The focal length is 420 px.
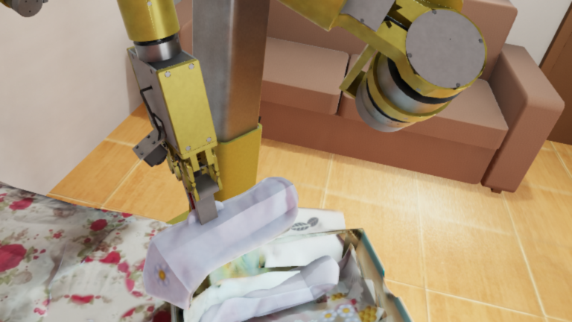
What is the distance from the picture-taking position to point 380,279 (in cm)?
70.9

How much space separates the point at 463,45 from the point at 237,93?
663mm

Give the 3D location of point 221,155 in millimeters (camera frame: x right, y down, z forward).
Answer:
(-155, -13, 1025)

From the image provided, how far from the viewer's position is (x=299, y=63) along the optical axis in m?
2.406

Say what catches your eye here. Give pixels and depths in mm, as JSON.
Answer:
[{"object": "white daisy sock", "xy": [205, 252], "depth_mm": 503}]

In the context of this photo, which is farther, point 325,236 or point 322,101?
point 322,101

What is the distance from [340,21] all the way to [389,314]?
50.5cm

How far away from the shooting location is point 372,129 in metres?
2.258

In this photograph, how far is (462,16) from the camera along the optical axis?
360 millimetres

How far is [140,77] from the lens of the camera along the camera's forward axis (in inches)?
17.07

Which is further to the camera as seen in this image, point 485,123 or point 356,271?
point 485,123

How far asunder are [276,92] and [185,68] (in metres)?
1.854

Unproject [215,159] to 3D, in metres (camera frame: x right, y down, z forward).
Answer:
(-0.075, -0.002, 0.450)

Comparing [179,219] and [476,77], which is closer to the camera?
[476,77]

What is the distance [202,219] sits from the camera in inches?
20.23

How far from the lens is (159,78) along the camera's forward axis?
14.70 inches

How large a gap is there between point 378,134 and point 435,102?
1928 millimetres

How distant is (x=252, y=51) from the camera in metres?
0.931
